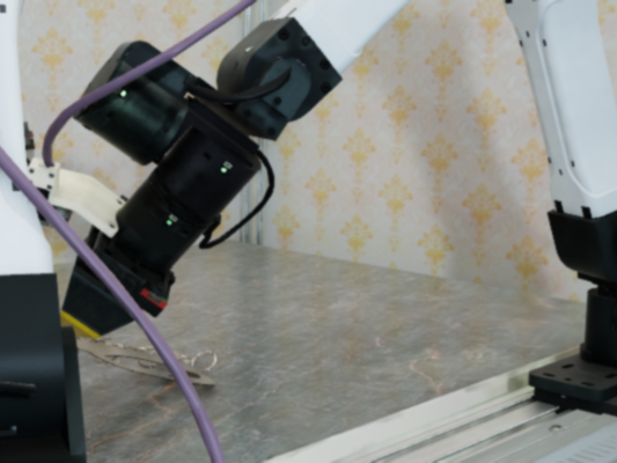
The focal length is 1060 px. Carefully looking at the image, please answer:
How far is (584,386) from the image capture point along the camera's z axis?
0.839m

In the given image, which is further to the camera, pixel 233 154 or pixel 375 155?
pixel 375 155

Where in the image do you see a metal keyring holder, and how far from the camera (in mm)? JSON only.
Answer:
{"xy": [98, 351], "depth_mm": 836}

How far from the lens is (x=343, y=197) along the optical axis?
61.09 inches

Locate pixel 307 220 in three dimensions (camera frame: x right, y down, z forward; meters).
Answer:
(-0.002, -0.017, 1.605)

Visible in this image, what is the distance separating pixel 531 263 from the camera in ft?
4.414

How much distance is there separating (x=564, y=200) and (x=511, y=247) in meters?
0.483

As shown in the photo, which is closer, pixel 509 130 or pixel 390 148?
pixel 509 130

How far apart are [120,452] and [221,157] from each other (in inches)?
8.45

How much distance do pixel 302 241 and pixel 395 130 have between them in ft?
0.810

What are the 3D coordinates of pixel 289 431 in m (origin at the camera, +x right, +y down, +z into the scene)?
(-0.014, 0.147, 0.782)

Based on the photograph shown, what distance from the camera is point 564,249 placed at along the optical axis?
907mm

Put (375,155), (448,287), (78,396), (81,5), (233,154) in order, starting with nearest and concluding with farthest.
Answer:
(78,396)
(233,154)
(448,287)
(81,5)
(375,155)

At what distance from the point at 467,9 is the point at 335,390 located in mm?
674

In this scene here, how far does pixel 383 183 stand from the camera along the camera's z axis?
1498 mm

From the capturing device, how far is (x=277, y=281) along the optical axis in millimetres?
1330

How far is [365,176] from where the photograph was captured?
59.83 inches

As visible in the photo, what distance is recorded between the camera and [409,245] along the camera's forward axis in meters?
1.477
